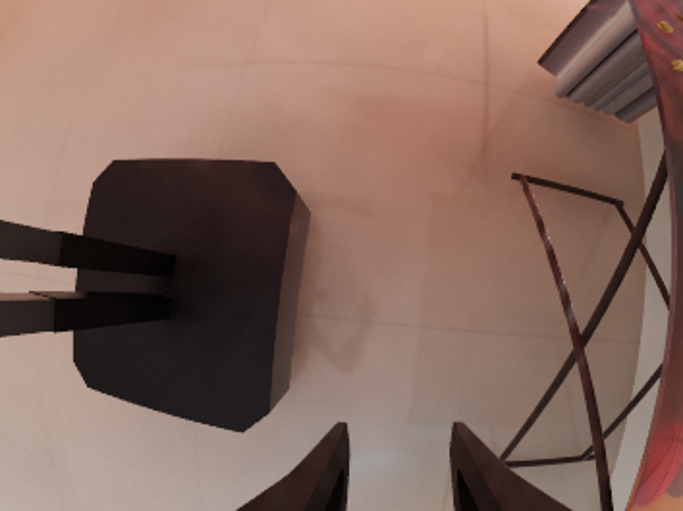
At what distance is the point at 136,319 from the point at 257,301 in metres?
0.260

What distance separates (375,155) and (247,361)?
0.664 metres

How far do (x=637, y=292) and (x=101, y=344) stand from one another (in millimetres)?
1650

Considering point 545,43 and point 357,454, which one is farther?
point 545,43

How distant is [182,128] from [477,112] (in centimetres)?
96.7

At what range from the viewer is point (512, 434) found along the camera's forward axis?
0.873m

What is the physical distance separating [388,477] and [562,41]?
1.485m

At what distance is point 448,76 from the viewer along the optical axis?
101.7cm

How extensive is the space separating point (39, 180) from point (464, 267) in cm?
172.4

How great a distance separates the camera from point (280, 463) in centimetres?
91.8

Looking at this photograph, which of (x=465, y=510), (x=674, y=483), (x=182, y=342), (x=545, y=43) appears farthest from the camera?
(x=545, y=43)

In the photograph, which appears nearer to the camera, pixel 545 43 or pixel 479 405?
pixel 479 405

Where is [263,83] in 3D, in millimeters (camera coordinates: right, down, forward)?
(-274, -570, 1059)

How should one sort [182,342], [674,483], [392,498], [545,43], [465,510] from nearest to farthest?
[465,510] → [674,483] → [182,342] → [392,498] → [545,43]

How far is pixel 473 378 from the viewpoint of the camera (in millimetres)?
905

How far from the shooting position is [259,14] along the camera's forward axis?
3.624ft

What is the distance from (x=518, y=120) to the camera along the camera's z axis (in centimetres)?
98.4

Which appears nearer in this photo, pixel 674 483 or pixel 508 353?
pixel 674 483

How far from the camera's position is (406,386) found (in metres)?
0.918

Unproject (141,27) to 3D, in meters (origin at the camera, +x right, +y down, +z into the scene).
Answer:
(-0.913, -1.008, 1.157)

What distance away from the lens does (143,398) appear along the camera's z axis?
72.0cm

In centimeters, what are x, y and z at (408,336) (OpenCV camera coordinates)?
(18.2, 22.4, 93.4)

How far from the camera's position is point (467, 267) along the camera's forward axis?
3.094ft
